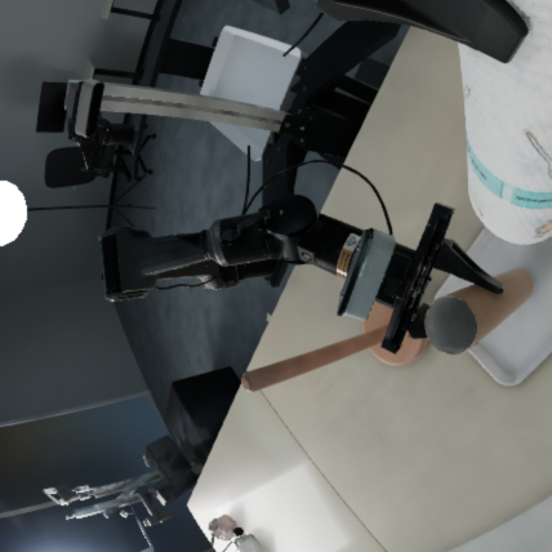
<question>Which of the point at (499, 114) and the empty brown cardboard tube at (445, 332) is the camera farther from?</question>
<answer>empty brown cardboard tube at (445, 332)</answer>
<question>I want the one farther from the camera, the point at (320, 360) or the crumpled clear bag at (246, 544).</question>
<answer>crumpled clear bag at (246, 544)</answer>
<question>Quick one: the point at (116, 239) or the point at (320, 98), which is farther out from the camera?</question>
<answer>point at (320, 98)</answer>
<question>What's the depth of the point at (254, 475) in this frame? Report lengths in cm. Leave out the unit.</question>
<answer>107.9</answer>
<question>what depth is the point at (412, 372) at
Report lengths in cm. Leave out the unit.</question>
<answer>59.9</answer>
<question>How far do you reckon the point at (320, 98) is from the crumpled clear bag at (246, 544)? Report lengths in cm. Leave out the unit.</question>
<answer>146.1</answer>
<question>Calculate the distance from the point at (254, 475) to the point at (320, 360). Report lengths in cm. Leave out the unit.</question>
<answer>81.9</answer>
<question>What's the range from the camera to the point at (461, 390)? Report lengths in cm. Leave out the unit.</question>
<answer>52.5</answer>
